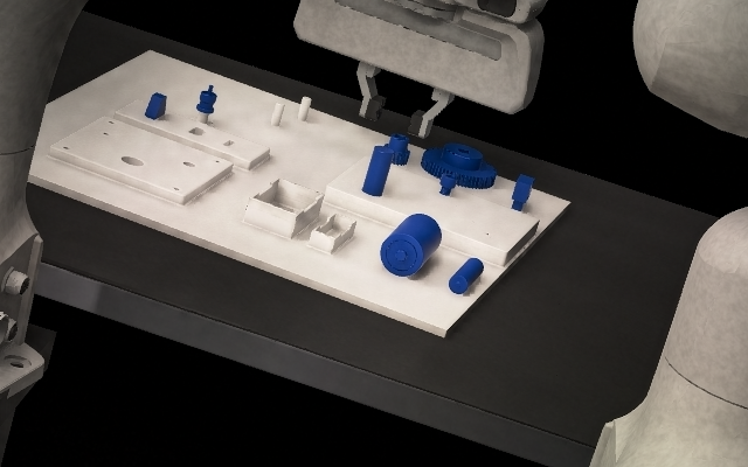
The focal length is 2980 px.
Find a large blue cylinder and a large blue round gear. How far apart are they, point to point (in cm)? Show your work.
Large blue cylinder: at (409, 256), depth ≈ 216.9 cm
Large blue round gear: at (483, 175), depth ≈ 242.2 cm
Offset in the image plane ≈ 9.0 cm
Depth offset = 242.2 - 216.9 = 25.3 cm
Straight-line distance = √(offset in the image plane² + depth offset²) = √(9.0² + 25.3²) = 26.9 cm
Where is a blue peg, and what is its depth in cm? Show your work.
Position in the image: (374, 181)
Opposite edges: (371, 194), (385, 147)
Span in pixels = √((385 - 371)² + (194 - 147)²) = 49 px
Physical span ≈ 3.8 cm
Depth = focal length · physical span / span in pixels = 2980 · 3.8 / 49 = 231.1 cm
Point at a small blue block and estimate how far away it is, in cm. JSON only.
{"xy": [153, 111], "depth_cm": 233.0}
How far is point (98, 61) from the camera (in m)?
2.482
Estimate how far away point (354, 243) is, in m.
2.216
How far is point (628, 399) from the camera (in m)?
2.087
